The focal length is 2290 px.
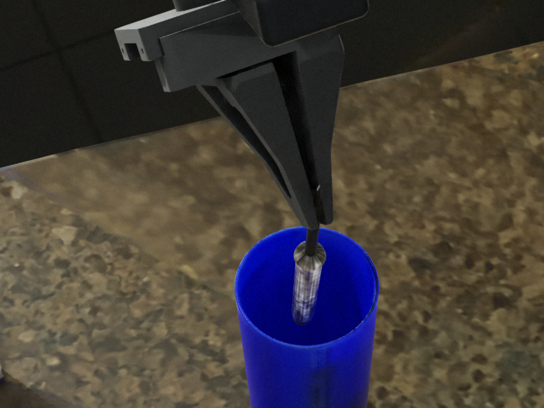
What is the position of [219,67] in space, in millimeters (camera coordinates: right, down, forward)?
(-21, -53, 894)

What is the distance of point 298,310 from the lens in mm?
1018

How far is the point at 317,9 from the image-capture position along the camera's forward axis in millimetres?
827

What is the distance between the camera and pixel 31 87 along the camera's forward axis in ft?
7.930

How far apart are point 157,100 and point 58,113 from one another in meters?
0.104

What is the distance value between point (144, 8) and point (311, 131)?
1.578 metres

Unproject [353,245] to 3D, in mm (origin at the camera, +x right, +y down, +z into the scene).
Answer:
(37, 19, 1031)

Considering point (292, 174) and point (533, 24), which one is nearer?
point (292, 174)

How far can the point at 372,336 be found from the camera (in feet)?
3.396

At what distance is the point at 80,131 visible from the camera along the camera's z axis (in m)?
2.383

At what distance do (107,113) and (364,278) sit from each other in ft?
4.525

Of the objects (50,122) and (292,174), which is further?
(50,122)

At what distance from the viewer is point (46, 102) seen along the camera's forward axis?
2.406m

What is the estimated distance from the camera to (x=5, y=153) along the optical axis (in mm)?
2369

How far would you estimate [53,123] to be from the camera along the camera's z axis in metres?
2.389

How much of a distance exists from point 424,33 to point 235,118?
1517 millimetres

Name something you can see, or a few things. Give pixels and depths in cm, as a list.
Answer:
- screwdriver (316, 257): 97.1 cm

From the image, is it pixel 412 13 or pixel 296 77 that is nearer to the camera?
pixel 296 77
